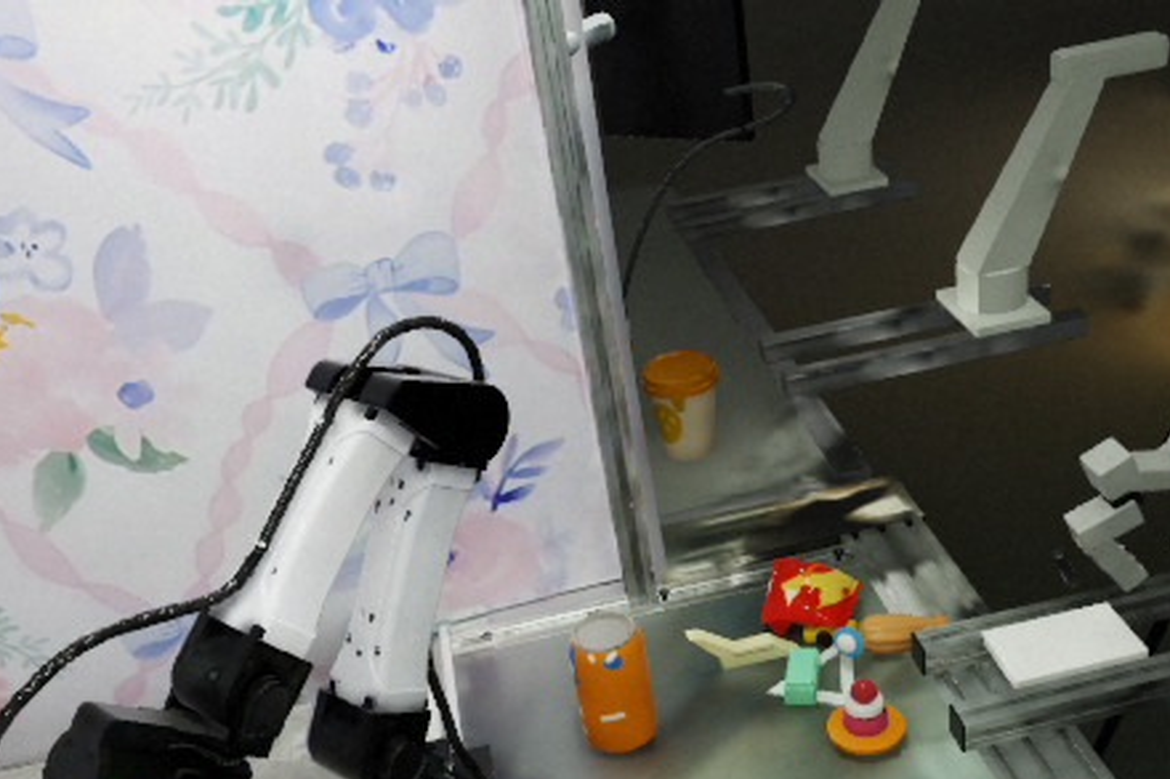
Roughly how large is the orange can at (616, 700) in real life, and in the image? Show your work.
Physical size ≈ 12.2 cm
Endpoints: (598, 611), (626, 749)
Size in pixels = √((626 − 598)² + (749 − 611)²) = 141 px
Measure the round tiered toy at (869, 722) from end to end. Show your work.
Physical size ≈ 5.5 cm
Endpoints: (843, 705), (898, 742)
Size in pixels = √((898 − 843)² + (742 − 705)²) = 66 px
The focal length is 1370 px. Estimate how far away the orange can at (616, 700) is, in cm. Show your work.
Depth = focal length × physical size / size in pixels = 1370 × 12.2 / 141 = 118.5 cm
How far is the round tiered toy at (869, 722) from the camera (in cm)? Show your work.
Depth = focal length × physical size / size in pixels = 1370 × 5.5 / 66 = 114.2 cm
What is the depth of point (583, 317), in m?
1.232
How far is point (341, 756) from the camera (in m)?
1.037
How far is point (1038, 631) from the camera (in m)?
1.215
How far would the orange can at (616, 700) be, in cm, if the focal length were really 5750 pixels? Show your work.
Depth = focal length × physical size / size in pixels = 5750 × 12.2 / 141 = 497.5 cm
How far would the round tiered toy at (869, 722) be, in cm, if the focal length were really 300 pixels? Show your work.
Depth = focal length × physical size / size in pixels = 300 × 5.5 / 66 = 25.0 cm
